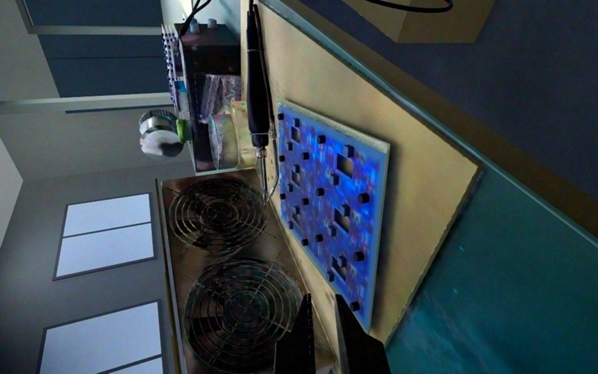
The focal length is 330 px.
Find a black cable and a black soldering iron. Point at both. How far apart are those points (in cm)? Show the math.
Black cable: at (438, 10), depth ≈ 32.0 cm
Black soldering iron: at (261, 93), depth ≈ 33.9 cm
Offset across the image ≈ 18.7 cm
Depth offset = 33.9 - 32.0 = 1.9 cm
Total distance = sqrt(offset across the image^2 + depth offset^2) = sqrt(18.7^2 + 1.9^2) = 18.8 cm
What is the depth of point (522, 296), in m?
0.12
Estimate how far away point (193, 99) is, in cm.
45.3
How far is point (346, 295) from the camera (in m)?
0.23
